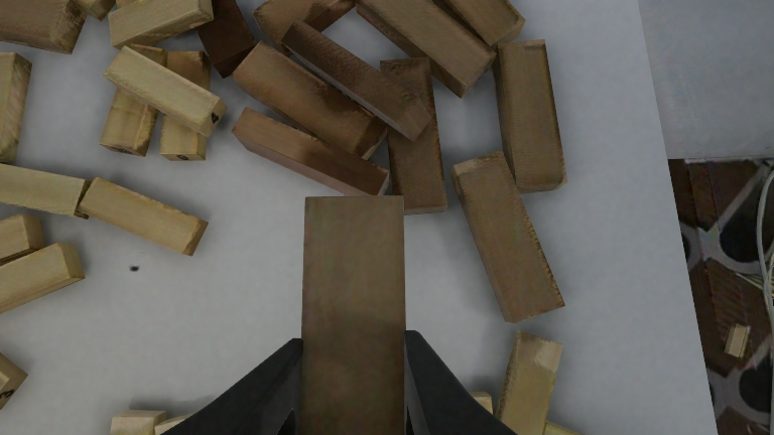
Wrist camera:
Before approaching the light block at (531, 367), the arm must first move 65 mm right and 55 mm down.
To be level with the light block at (531, 367), the gripper must still advance 58 mm.
